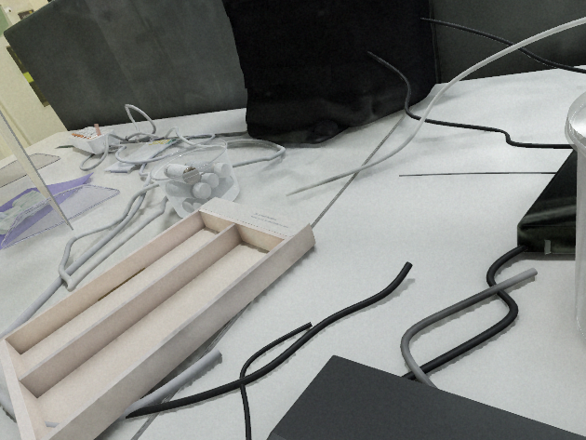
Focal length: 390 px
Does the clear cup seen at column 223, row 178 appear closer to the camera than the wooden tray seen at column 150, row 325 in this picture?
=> No
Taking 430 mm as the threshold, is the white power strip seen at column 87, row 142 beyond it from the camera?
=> Yes
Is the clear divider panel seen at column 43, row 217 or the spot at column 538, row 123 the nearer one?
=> The spot at column 538, row 123
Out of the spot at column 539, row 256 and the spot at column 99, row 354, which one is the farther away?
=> The spot at column 99, row 354
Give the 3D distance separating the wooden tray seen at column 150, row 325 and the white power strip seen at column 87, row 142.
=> 824 mm
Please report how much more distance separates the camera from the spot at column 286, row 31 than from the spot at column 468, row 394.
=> 394 mm
